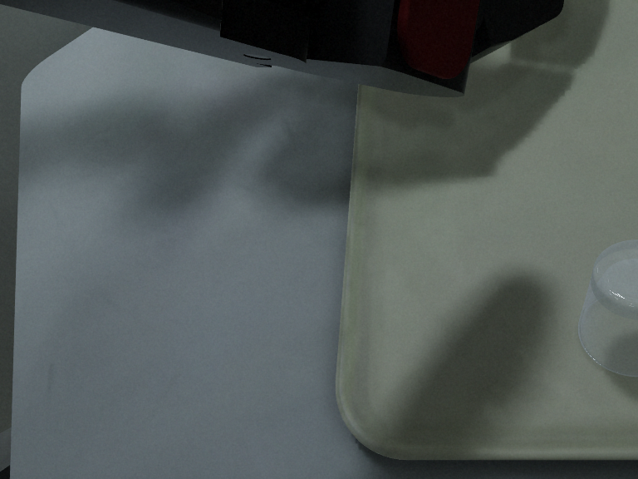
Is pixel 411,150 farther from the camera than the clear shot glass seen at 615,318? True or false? True
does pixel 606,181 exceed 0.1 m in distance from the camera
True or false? True
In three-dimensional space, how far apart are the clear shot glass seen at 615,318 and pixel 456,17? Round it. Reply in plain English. The distance is about 0.10 m.
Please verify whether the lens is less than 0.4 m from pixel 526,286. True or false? True
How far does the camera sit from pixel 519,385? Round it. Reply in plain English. It's about 0.18 m away.
